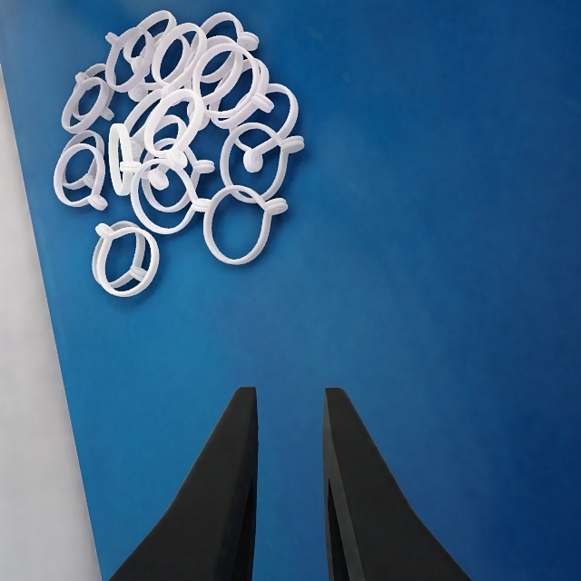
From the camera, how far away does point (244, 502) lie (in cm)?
7.7

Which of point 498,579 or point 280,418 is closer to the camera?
point 498,579

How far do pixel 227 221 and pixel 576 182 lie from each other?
7.19 inches

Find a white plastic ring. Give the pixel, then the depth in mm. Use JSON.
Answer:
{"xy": [291, 144], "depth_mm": 291}

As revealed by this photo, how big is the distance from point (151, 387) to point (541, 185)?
0.771 feet

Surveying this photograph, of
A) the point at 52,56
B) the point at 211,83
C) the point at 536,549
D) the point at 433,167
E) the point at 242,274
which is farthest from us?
the point at 52,56

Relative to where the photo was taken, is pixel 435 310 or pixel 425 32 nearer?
pixel 435 310

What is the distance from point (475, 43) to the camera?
0.270 metres

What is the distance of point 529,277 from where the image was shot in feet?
0.775

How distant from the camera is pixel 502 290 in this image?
241 mm

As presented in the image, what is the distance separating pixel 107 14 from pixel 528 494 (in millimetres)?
429

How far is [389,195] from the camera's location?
0.905ft

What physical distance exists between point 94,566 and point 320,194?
0.252 metres

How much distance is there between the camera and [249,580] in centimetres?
8.7

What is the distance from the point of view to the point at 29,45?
46.6 centimetres

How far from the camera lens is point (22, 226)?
414mm

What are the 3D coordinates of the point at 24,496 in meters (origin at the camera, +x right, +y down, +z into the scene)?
(-0.150, 0.116, 0.308)

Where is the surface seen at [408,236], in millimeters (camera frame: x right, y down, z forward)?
(57, -26, 267)
